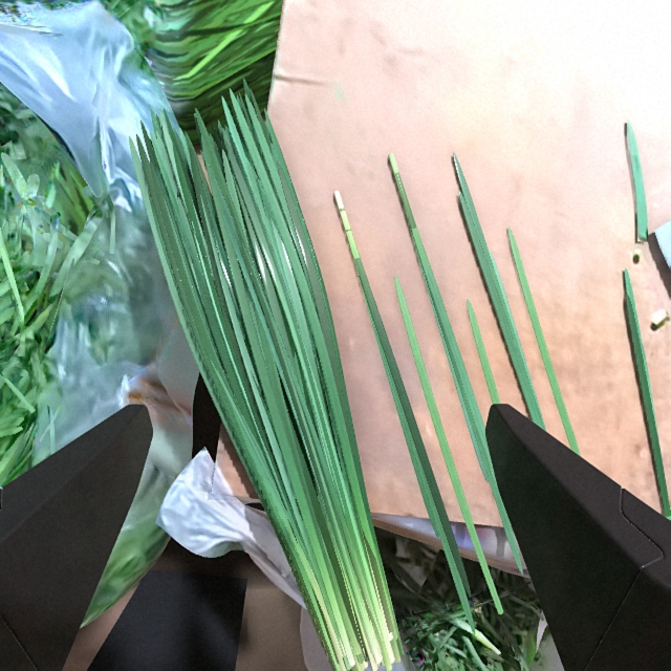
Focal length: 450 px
Please report the distance between the lens and the green onion stalk located at [444, 322]. Answer: Looking through the camera, the green onion stalk located at [444, 322] is about 0.304 m away.
Which one is more in the foreground, the surface at [98, 382] or the green leaf located at [413, 340]? Answer: Of the green leaf located at [413, 340] and the surface at [98, 382], the one nearer the lens is the green leaf located at [413, 340].
Does the camera see the surface at [426, 464] at a greater distance than the surface at [125, 185]? Answer: no
The surface at [47, 620] vs the surface at [44, 206]: is the first one farther from the camera? Answer: no
Is it the surface at [593, 482] or the surface at [353, 121] that's farther from the camera? Answer: From the camera's viewpoint, the farther of the surface at [593, 482] and the surface at [353, 121] is the surface at [353, 121].
